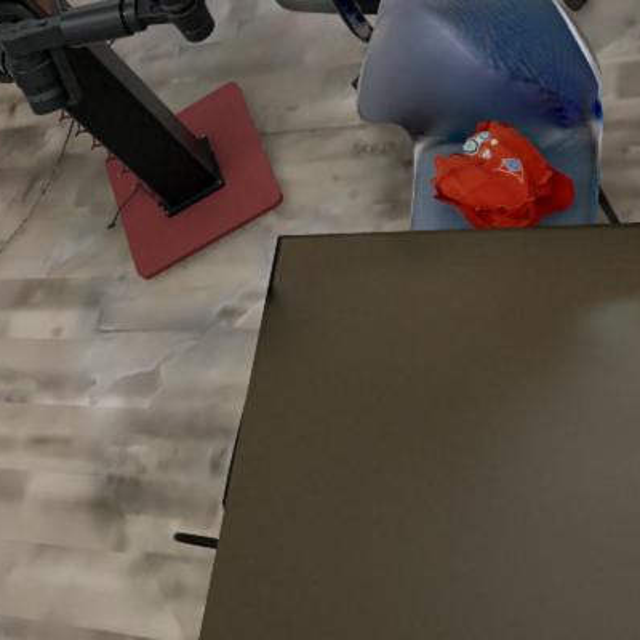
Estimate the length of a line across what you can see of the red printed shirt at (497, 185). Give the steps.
Actual span ≈ 20.9 cm
Edges: (466, 220), (533, 145)
Span in pixels = sqrt((533 - 466)^2 + (220 - 145)^2) = 101 px
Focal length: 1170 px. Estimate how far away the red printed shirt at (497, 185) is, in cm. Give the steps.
Distance from the camera = focal length * actual span / span in pixels = 1170 * 20.9 / 101 = 242.1 cm
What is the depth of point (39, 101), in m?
2.28
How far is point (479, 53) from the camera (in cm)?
228.4
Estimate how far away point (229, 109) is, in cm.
336.5
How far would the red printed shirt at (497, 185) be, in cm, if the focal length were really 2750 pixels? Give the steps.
Distance from the camera = focal length * actual span / span in pixels = 2750 * 20.9 / 101 = 569.1 cm
